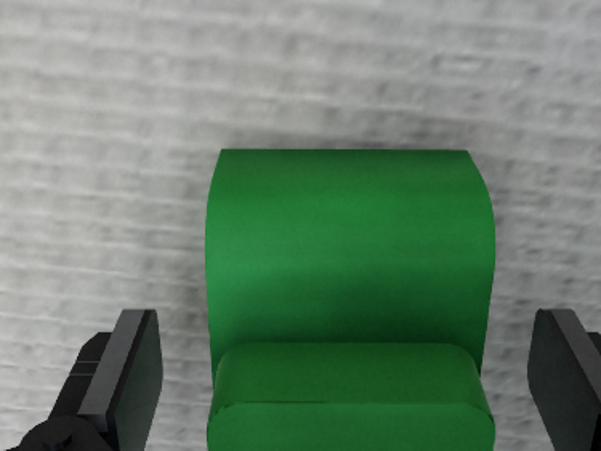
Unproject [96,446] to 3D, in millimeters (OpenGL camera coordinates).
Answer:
(-33, -36, -119)

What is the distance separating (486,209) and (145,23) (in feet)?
0.30

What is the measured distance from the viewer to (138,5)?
167 mm

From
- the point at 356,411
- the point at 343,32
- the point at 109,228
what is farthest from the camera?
the point at 109,228

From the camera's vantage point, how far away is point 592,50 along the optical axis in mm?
171

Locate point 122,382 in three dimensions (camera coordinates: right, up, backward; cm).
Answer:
(-3.3, -2.9, -13.5)

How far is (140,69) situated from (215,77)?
0.060ft

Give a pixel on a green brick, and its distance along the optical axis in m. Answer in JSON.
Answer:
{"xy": [295, 318], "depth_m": 0.161}

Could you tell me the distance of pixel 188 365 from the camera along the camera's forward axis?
0.21 meters

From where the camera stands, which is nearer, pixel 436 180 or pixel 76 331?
pixel 436 180

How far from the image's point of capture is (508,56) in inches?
6.75

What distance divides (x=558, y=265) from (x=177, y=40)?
11.7cm

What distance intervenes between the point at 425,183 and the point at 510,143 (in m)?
0.03

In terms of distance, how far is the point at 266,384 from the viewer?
0.494 feet

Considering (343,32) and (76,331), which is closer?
(343,32)

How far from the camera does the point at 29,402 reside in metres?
0.22

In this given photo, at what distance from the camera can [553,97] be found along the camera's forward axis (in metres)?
0.18

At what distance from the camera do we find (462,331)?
16.2cm
